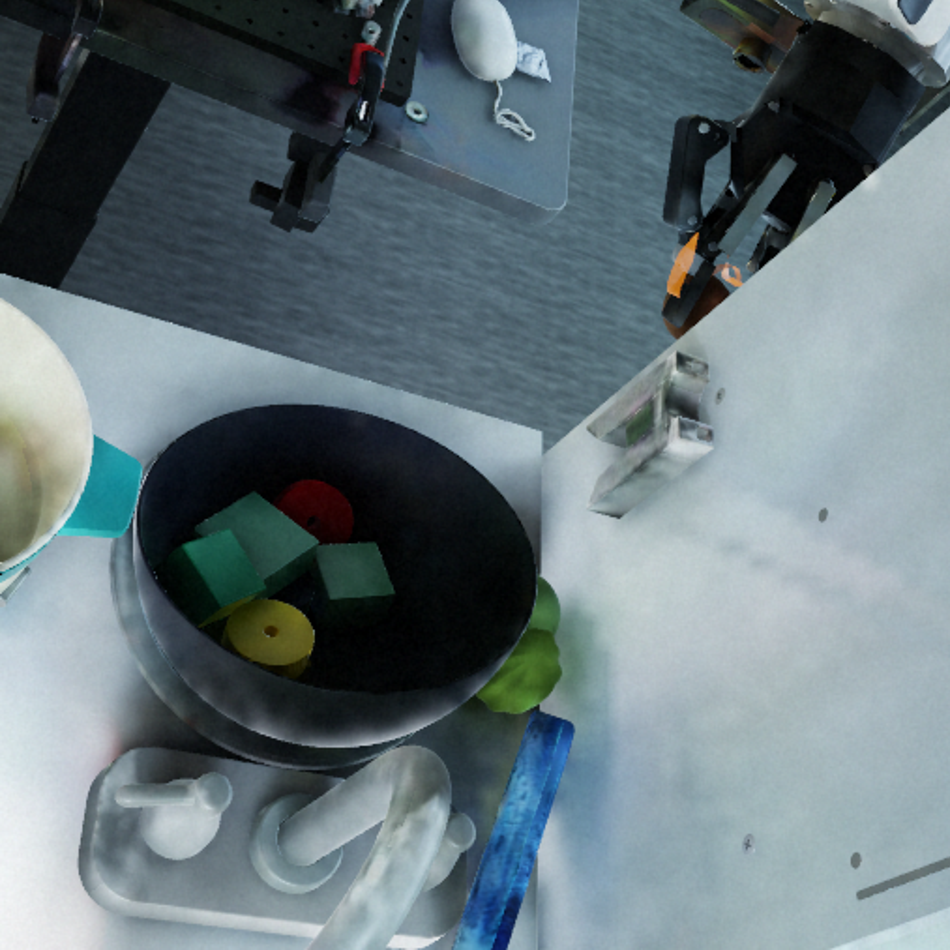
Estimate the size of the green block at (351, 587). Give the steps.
Actual span ≈ 3.7 cm
Endpoints: (348, 543), (355, 625)
Span in the image = √((355 − 348)² + (625 − 543)²) = 82 px
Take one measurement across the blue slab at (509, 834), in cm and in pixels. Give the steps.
Actual span ≈ 2.0 cm
Endpoints: (491, 828), (539, 844)
Span in the image = √((539 − 491)² + (844 − 828)²) = 51 px
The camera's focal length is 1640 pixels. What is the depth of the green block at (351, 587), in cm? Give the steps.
Depth = focal length × actual span ÷ span in the image = 1640 × 3.7 ÷ 82 = 74.0 cm
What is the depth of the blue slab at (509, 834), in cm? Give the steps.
Depth = focal length × actual span ÷ span in the image = 1640 × 2.0 ÷ 51 = 64.3 cm
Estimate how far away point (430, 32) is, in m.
1.38
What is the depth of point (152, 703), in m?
0.66
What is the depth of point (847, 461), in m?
0.60
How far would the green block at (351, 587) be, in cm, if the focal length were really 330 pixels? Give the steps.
Depth = focal length × actual span ÷ span in the image = 330 × 3.7 ÷ 82 = 14.9 cm
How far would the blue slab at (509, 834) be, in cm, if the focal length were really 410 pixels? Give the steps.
Depth = focal length × actual span ÷ span in the image = 410 × 2.0 ÷ 51 = 16.1 cm
